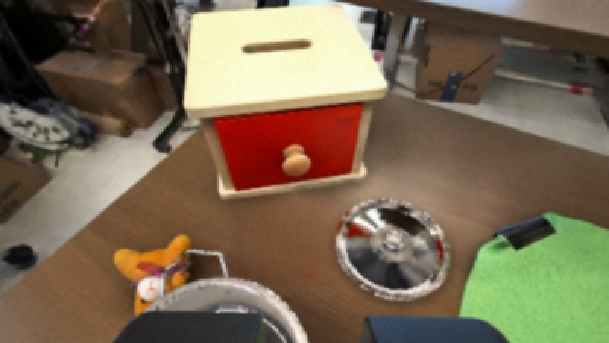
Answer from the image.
Please estimate how far the pot lid at column 409, row 240 lies from the wooden box at column 265, row 135.
[A] 88 millimeters
[B] 151 millimeters
Answer: B
hey which is further back, the wooden box at column 265, row 135 or the spot at column 441, row 181
[A] the spot at column 441, row 181
[B] the wooden box at column 265, row 135
Answer: A
distance from the spot at column 495, row 252 to the spot at column 348, row 311?
[A] 63 millimeters
[B] 30 millimeters
[C] 134 millimeters
Answer: C
Depth of the spot at column 315, row 131 from the viewer?
[A] 252 millimeters
[B] 66 millimeters
[C] 129 millimeters
Answer: A
Camera distance of the spot at column 348, row 311?
[A] 370 millimeters
[B] 223 millimeters
Answer: B
Measure the spot at column 571, row 34 to the spot at column 213, row 269, straight line.
[A] 343 millimeters
[B] 221 millimeters
[C] 531 millimeters
Answer: A
